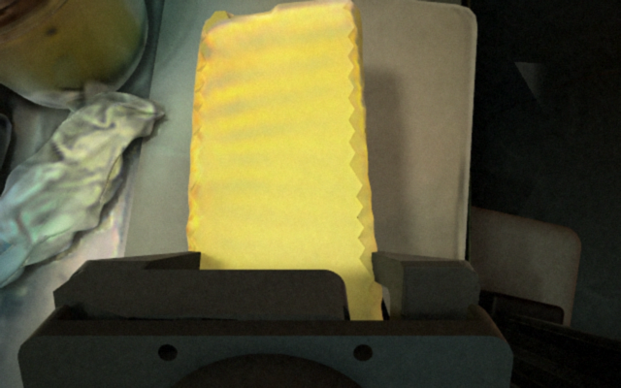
Find the distance between the crumpled rag located at (54, 192) and the camera. Give it in cm. Around 27.8 centimetres.
Is the spot at pixel (101, 111) nearer than 20 centimetres to the camera or not? True or false? False.
Let me know the depth of the spot at pixel (318, 223). Give it in cm. Around 17.2 centimetres.
Looking at this photo, what's the depth of the spot at pixel (606, 72)? Give it in cm. Around 117.9 centimetres.
Distance of the spot at pixel (231, 11) from the lens? Give it in cm. Around 31.0 centimetres.
Depth estimate for the spot at pixel (121, 329), please. Give it in cm. Around 10.2 centimetres.
For this image, determine the depth of the spot at pixel (530, 159). Give it in cm. Around 115.0 centimetres.
